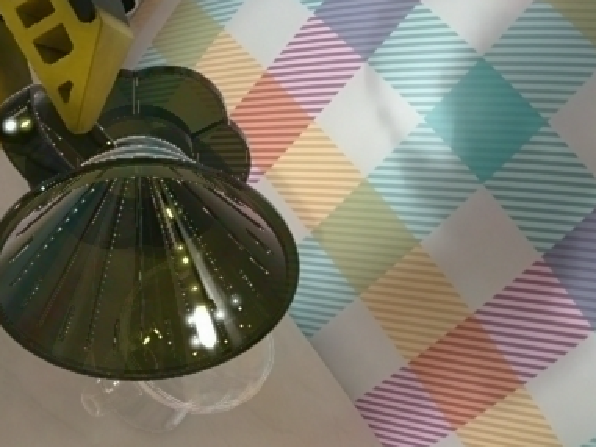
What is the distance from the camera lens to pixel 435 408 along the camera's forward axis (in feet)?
1.69

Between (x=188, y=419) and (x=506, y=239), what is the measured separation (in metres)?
0.33

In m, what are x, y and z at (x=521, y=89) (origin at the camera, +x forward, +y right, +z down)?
(0.471, 0.216, -0.128)

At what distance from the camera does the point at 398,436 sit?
1.752 feet

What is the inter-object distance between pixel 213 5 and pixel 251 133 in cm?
18.1

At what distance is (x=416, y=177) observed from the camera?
527 millimetres

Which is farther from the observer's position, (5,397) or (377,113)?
(377,113)

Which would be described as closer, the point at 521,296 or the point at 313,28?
the point at 521,296

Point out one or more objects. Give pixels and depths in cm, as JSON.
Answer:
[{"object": "dark green dripper", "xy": [144, 280], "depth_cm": 21.3}]

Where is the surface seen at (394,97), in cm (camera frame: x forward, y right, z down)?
(53.4, 10.2, -12.9)

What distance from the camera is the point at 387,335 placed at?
21.38 inches

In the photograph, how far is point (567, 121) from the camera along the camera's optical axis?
1.483 ft

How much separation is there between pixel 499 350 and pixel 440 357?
0.204 ft

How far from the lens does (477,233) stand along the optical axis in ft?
1.64

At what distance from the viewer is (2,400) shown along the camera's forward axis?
278 millimetres

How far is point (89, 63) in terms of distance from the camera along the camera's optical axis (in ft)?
0.46

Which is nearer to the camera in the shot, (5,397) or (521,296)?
(5,397)

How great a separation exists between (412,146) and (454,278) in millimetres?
137
